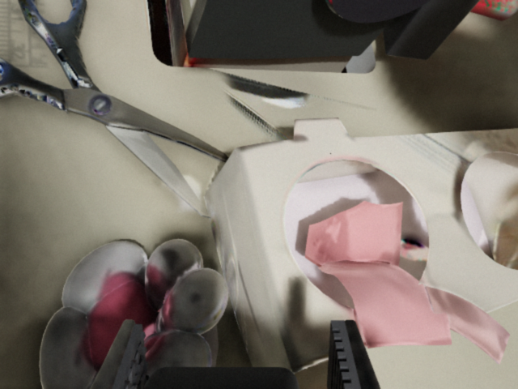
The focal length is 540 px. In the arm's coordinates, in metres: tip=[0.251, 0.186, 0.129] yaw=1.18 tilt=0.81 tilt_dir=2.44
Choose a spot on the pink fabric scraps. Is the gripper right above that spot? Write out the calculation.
Pink fabric scraps: pixel (390, 298)
Going straight down, the gripper lands at: (195, 366)
Offset right in the picture ≈ 0.083 m
Offset up in the picture ≈ 0.029 m
Picture right, in the arm's axes = (cos(yaw), sin(yaw)) = (cos(1.18), sin(1.18)) = (0.381, 0.925)
Picture up, in the arm's axes = (-sin(yaw), cos(yaw)) = (-0.925, 0.381)
Move = offset right × picture right + offset up × picture up = 0.083 × (0.381, 0.925) + 0.029 × (-0.925, 0.381) = (0.005, 0.088) m
New position = tip + move = (0.251, 0.186) + (0.005, 0.088) = (0.256, 0.274) m
Length of the move = √(0.005² + 0.088²) = 0.088 m
Lined up (within 0.02 m)? 0.088 ≥ 0.02, so no
